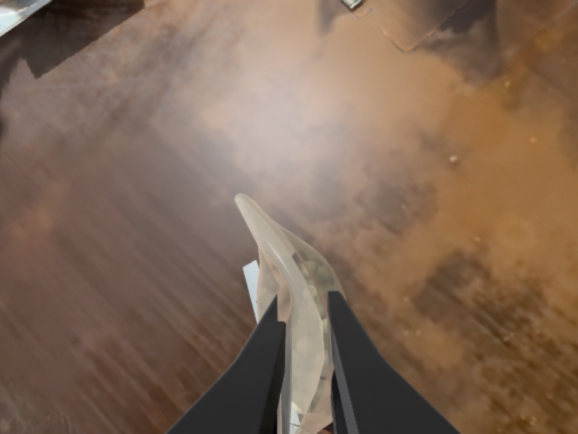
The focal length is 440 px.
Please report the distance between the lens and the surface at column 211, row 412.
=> approx. 6.3 cm
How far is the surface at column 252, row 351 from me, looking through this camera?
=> approx. 8.0 cm
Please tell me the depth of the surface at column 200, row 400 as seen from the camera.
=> approx. 6.6 cm
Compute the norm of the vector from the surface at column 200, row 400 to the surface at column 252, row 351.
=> approx. 1.5 cm
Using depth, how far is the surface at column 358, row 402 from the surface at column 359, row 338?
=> approx. 2.0 cm
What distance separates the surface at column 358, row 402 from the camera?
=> approx. 6.3 cm
